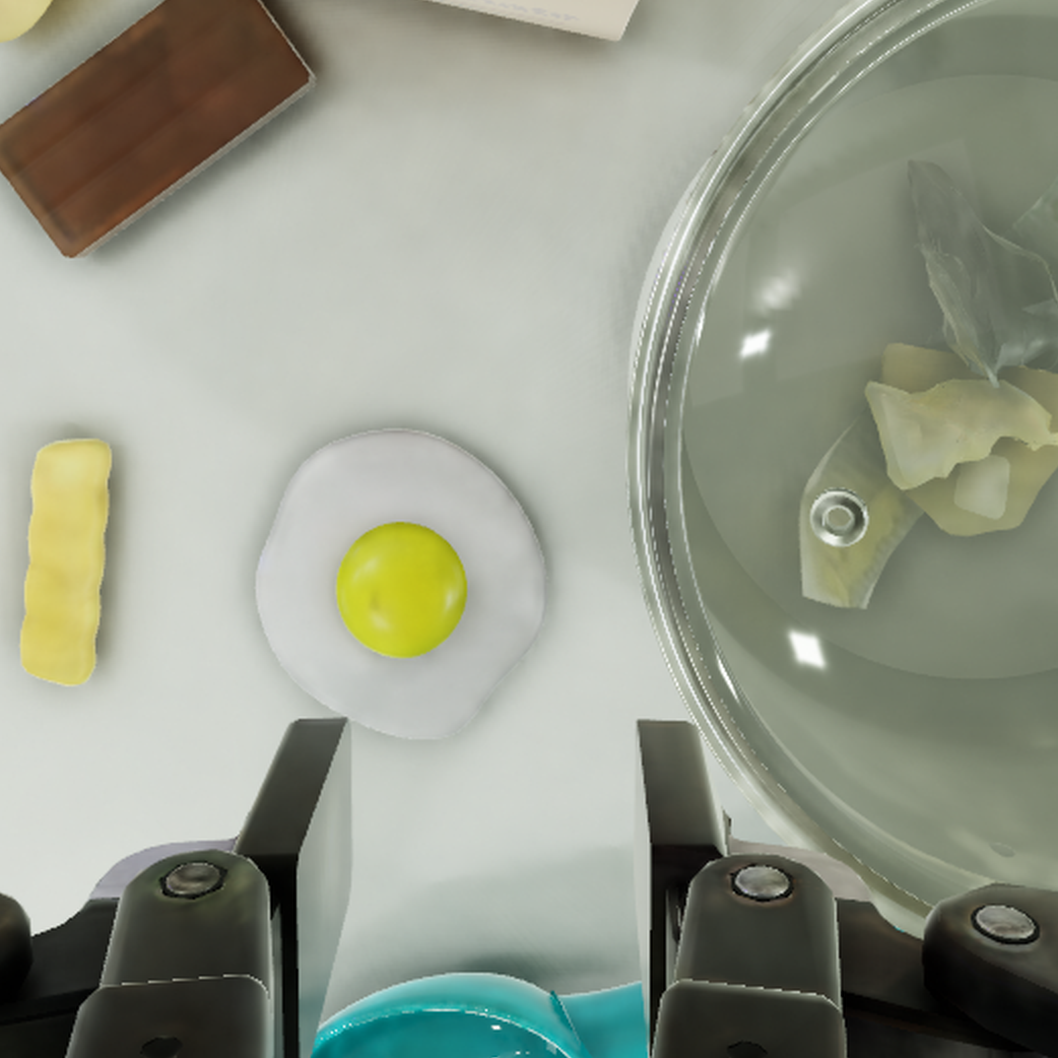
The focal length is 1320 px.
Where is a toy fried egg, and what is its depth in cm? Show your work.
Position in the image: (399, 622)
Edges: (288, 487), (507, 672)
Apparent span = √((507 - 288)² + (672 - 487)²) = 287 px
Actual span ≈ 6.6 cm
Depth = focal length · actual span / apparent span = 1320 · 6.6 / 287 = 30.4 cm
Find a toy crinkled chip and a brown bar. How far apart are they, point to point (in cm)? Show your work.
Toy crinkled chip: pixel (51, 630), depth ≈ 29.8 cm
Brown bar: pixel (143, 151), depth ≈ 28.9 cm
Gap in the image plane ≈ 10.9 cm
Depth gap = 29.8 - 28.9 = 0.9 cm
Total distance = √(gap in the image plane² + depth gap²) = √(10.9² + 0.9²) = 10.9 cm
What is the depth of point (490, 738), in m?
0.310
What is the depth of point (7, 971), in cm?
10.1
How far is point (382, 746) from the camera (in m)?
0.311
